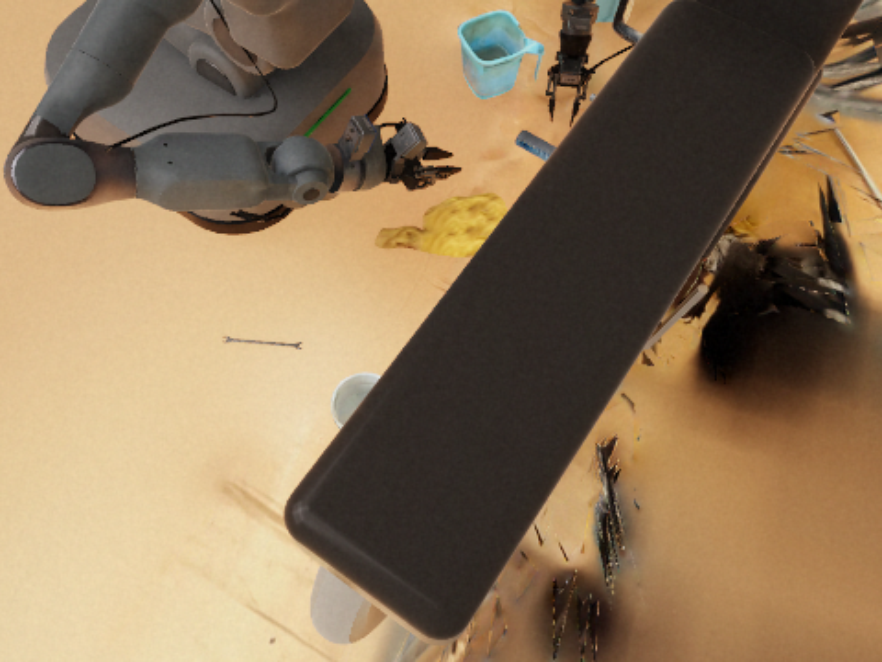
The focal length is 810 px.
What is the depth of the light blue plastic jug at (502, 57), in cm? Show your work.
True size ≈ 17.3 cm
Edges: (487, 13), (512, 87)
Size in the image = √((512 − 487)² + (87 − 13)²) = 78 px
Depth = focal length × true size ÷ size in the image = 810 × 17.3 ÷ 78 = 179.7 cm
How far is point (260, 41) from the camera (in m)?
1.349
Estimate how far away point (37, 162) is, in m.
1.001
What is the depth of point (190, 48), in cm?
155.7
